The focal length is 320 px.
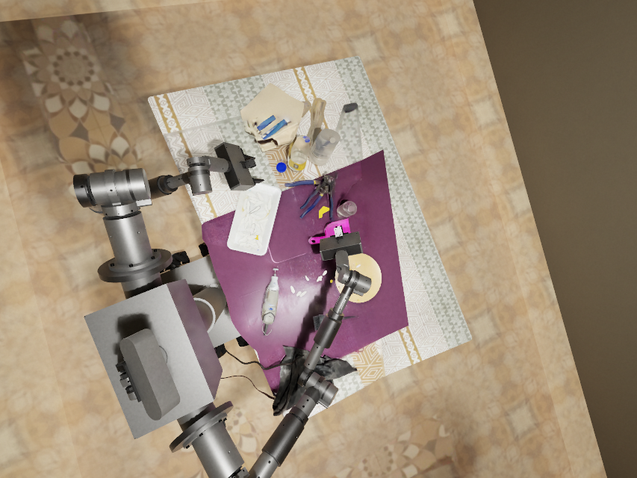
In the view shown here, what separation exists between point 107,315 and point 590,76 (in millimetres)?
2742

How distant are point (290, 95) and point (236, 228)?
23.39 inches

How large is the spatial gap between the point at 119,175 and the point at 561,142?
2.679m

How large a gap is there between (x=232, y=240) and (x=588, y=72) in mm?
2363

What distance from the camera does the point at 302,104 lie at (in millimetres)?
1318

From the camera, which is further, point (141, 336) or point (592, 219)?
point (592, 219)

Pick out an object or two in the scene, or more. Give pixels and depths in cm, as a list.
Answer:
- tall translucent bottle (320, 149): 130.0 cm
- yellow label plastic bottle (297, 149): 126.8 cm
- white foam tray (274, 195): 131.0 cm
- beige fabric bag (266, 111): 131.8 cm

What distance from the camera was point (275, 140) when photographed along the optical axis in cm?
131.5

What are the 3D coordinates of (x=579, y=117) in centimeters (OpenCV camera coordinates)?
(169.6, -79.3, 207.7)

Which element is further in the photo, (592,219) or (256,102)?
(592,219)

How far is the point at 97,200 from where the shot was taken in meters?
0.703

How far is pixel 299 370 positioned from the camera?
1259 mm

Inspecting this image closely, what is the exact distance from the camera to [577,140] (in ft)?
6.973

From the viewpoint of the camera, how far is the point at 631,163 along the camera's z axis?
1878 mm

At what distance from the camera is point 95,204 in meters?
0.733

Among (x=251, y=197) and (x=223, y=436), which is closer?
(x=223, y=436)

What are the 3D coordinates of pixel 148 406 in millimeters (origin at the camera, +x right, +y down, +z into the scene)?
(-303, 297, 561)

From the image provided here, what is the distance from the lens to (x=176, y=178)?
90.8 cm
